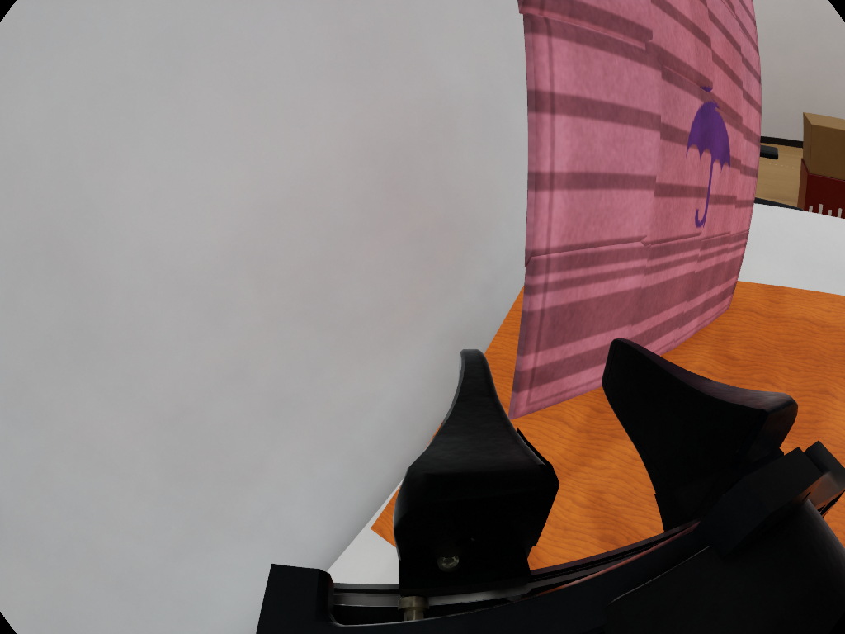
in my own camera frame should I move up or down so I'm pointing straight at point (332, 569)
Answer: Shift down, then it points at point (332, 569).
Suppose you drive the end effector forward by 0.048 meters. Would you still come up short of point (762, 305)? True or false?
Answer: True
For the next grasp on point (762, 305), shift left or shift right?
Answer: I'd say right.
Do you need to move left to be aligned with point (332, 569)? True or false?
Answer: True
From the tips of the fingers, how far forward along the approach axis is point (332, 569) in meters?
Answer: 0.093 meters or so.
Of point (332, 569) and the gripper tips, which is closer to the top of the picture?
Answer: The gripper tips are closer to the top edge than point (332, 569).
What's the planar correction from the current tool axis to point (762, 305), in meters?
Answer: Move the gripper 0.294 meters right and 0.022 meters down.
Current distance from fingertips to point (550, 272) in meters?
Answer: It's 0.033 meters.
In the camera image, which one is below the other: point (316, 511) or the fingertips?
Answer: In the camera image, point (316, 511) is below the fingertips.
